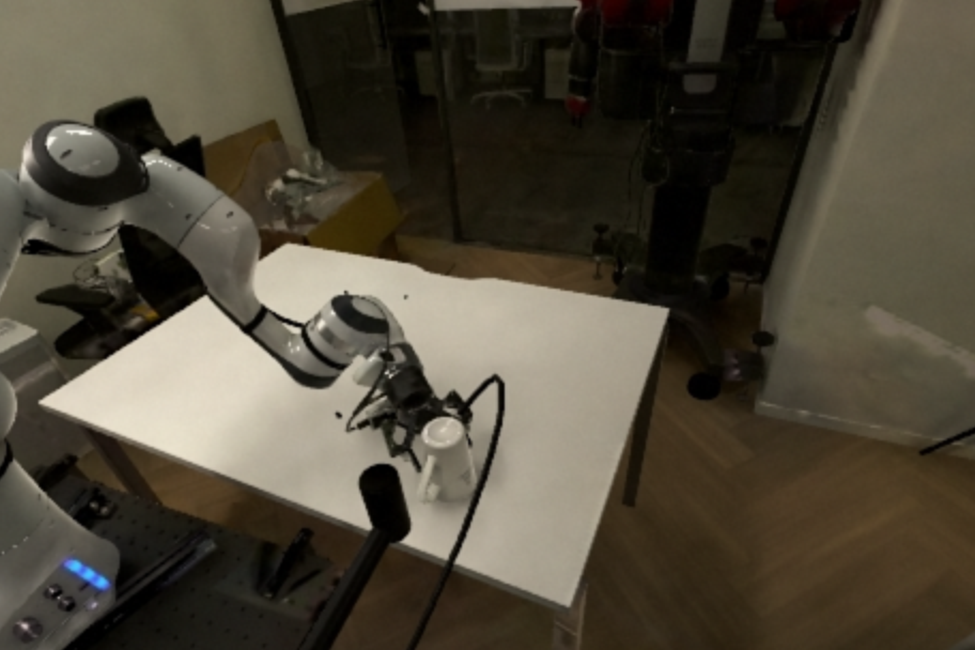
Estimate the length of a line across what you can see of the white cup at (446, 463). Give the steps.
Actual size ≈ 14.4 cm
Opposite edges: (446, 416), (446, 501)
Apparent size = 501 - 416 = 85 px
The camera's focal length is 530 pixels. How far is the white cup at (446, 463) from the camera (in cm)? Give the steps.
Depth = focal length · actual size / apparent size = 530 · 14.4 / 85 = 89.8 cm
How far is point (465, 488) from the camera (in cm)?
87.2
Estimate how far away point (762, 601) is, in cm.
144.4
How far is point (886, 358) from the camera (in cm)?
167.6
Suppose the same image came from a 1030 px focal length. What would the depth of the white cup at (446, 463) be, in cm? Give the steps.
Depth = focal length · actual size / apparent size = 1030 · 14.4 / 85 = 174.5 cm
